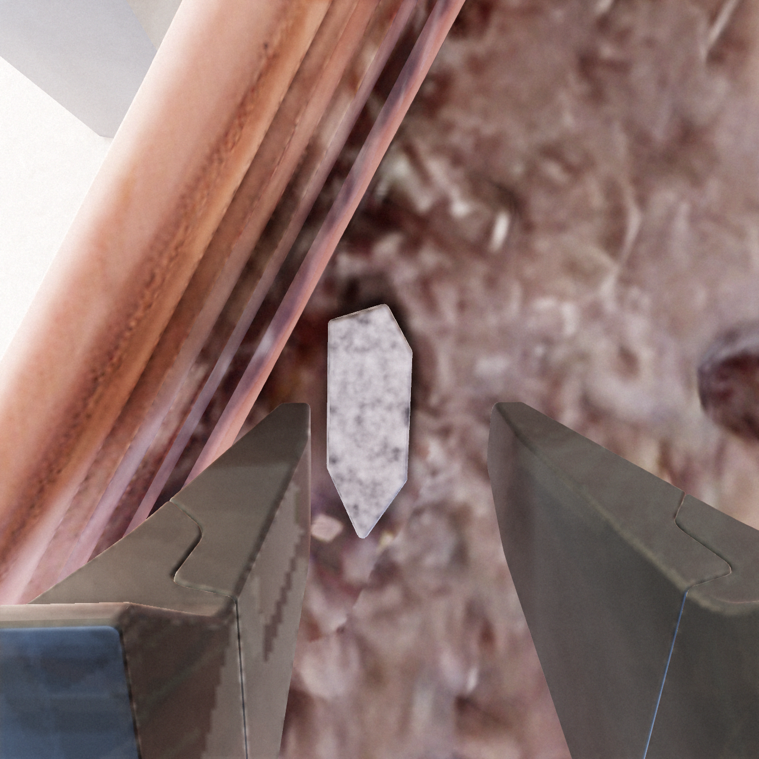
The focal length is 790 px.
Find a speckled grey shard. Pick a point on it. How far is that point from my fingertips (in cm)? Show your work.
Where the fingertips would meet: pixel (400, 437), depth ~ 11.3 cm
Speckled grey shard: pixel (372, 406), depth ~ 13.1 cm
Forward = object depth - fingertip depth = 13.1 - 11.3 = 1.8 cm
Right of the fingertips ~ -0.4 cm
Down from the fingertips ~ -0.4 cm
Distance = sqrt(forward**2 + right**2 + down**2) = sqrt(1.8**2 + (-0.4)**2 + (-0.4)**2) = 1.9 cm
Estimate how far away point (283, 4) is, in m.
0.079
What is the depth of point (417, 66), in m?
0.132
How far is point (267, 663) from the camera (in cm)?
7.5
